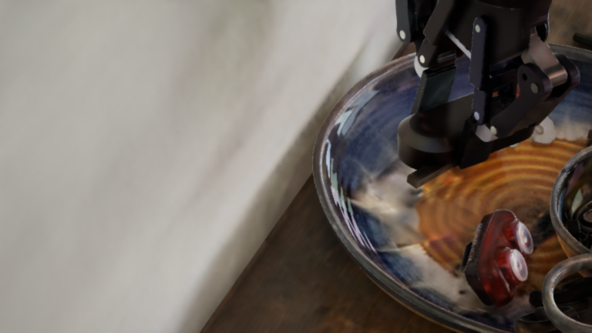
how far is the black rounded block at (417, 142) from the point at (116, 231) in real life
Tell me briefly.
Estimated: 0.20 m.
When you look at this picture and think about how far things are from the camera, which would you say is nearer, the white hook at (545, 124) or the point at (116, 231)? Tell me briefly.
The point at (116, 231) is nearer the lens.
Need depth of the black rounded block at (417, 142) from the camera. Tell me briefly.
Looks like 1.14 m.
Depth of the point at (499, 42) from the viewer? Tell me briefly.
The point at (499, 42) sits about 1.08 m away.
